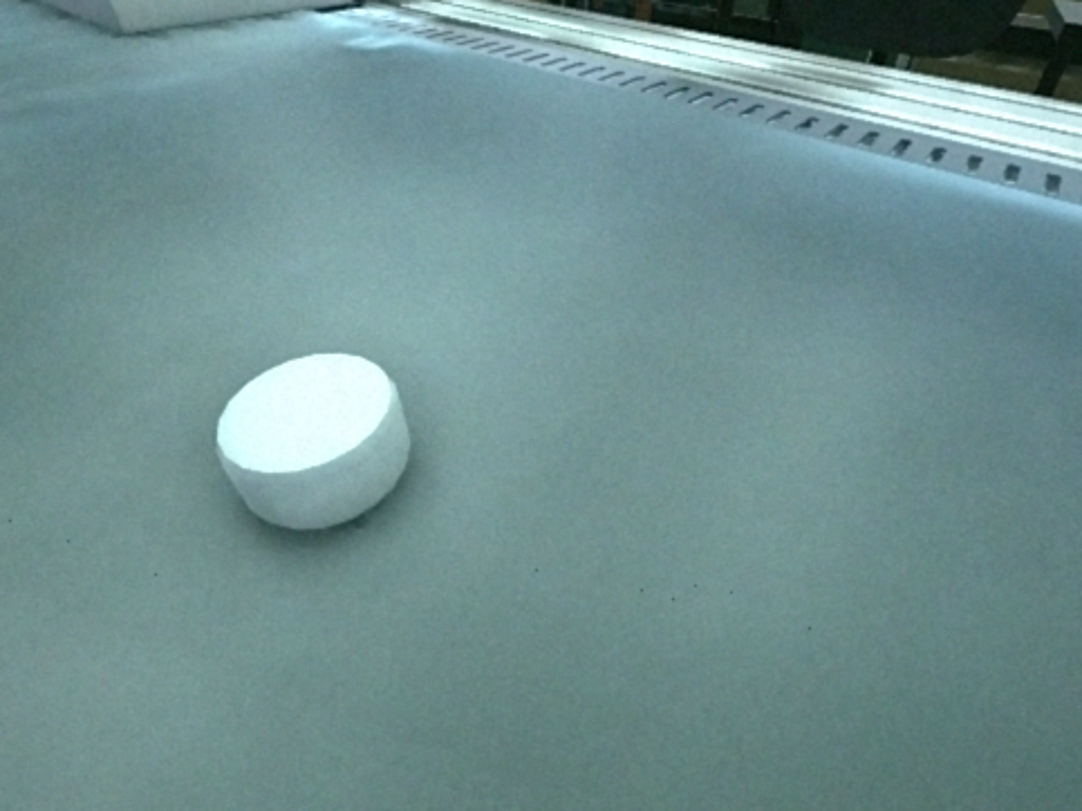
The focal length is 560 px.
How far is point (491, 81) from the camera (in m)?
0.227
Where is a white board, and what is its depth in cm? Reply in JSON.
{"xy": [135, 3], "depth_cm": 25.8}
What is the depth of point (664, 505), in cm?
7.8
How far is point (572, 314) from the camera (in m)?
0.110
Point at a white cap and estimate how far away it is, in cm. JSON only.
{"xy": [296, 464], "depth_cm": 6.4}
